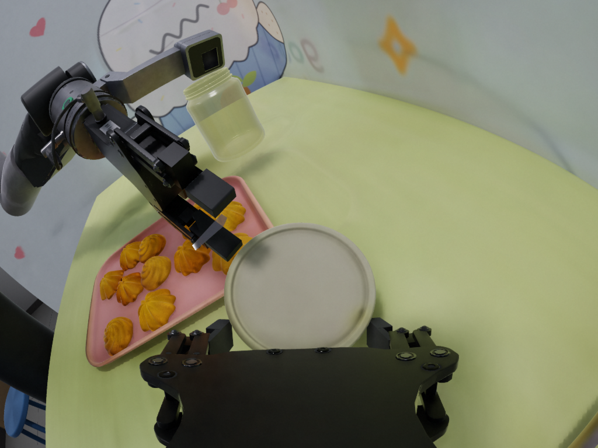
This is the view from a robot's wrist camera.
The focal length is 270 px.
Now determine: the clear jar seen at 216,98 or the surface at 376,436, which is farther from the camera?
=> the clear jar seen at 216,98
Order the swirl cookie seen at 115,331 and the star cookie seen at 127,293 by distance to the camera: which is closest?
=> the swirl cookie
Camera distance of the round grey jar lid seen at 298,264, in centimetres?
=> about 14.3 cm
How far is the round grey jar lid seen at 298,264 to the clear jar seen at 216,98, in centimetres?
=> about 26.7 cm
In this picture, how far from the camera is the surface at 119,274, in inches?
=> about 10.8 in
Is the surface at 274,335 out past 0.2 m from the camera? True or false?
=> false
